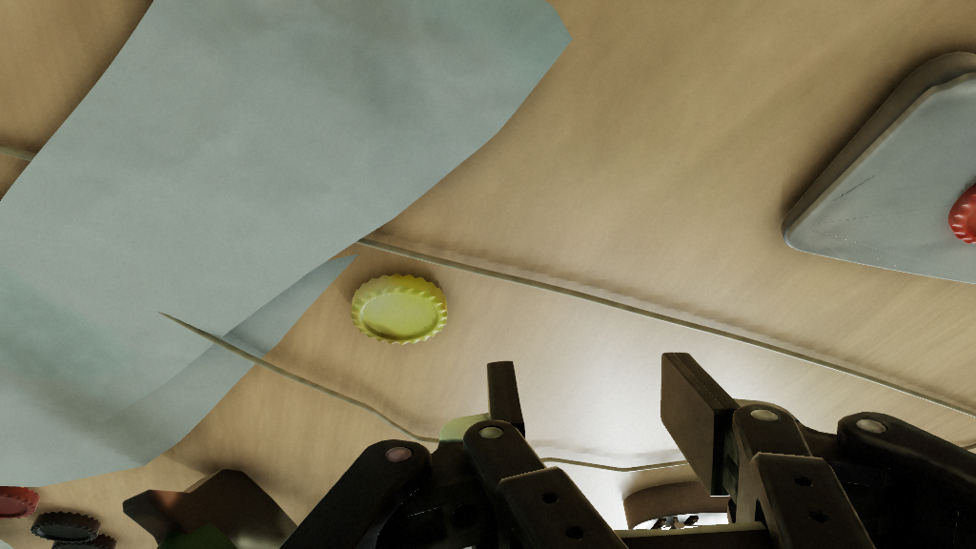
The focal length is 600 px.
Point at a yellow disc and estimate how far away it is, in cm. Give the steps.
Location: (410, 310)
Endpoints: (351, 305), (446, 312)
Span in the image = sqrt((446 - 351)**2 + (312 - 305)**2) = 95 px
Actual span ~ 3.1 cm
Depth = focal length * actual span / span in the image = 600 * 3.1 / 95 = 19.6 cm
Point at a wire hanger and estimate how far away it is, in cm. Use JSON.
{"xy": [627, 309], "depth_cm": 20.7}
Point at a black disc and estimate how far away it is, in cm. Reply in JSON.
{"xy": [47, 528], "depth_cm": 32.5}
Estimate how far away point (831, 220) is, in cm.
17.2
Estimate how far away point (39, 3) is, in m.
0.123
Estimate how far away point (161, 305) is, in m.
0.190
